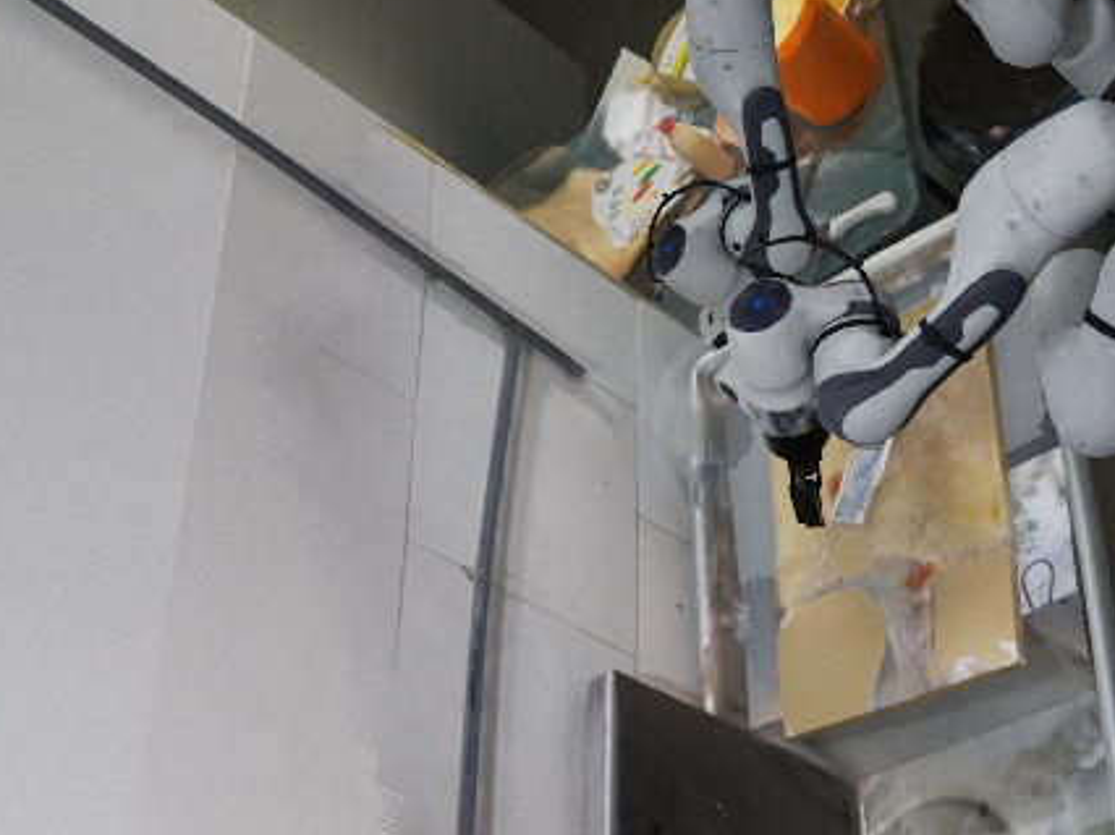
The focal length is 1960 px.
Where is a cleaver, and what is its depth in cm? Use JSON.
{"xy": [862, 493], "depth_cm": 275.3}
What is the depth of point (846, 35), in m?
3.258
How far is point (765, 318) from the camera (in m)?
1.986
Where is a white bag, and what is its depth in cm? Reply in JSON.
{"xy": [621, 100], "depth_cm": 364.7}
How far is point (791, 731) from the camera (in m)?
2.702
